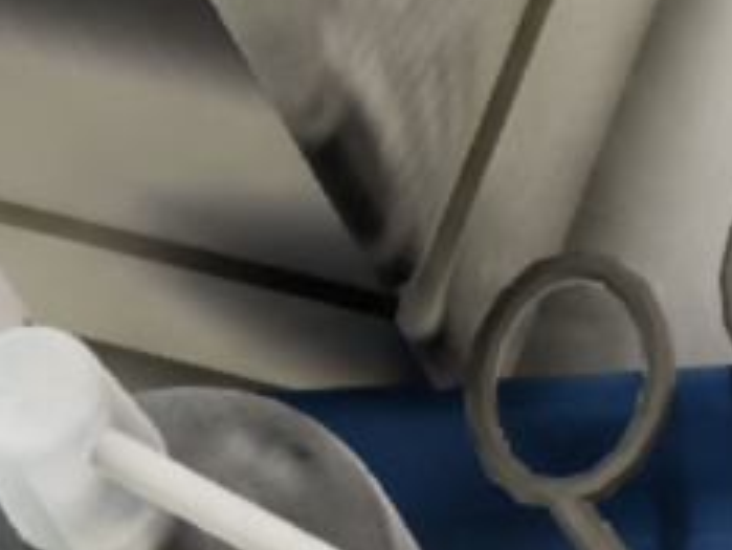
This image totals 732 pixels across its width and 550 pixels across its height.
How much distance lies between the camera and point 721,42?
712 mm

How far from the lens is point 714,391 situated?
68.3 centimetres

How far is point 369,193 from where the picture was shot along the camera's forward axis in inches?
25.87

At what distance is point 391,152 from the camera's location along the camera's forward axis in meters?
0.66

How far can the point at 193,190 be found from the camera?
2.186 feet

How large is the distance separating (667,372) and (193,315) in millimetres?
50

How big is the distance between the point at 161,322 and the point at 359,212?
0.162 feet

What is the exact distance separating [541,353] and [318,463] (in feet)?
0.22

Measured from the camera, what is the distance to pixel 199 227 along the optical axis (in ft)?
2.21

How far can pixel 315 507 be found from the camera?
0.64m

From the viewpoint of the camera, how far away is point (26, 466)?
60.0cm

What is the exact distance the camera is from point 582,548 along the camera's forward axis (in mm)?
674

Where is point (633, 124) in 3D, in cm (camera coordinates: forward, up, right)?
(71.0, 1.5, 2.7)

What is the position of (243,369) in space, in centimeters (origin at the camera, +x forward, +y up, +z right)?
(70.6, -0.9, -1.2)

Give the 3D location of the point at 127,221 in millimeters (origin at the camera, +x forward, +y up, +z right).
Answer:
(681, 5, -23)
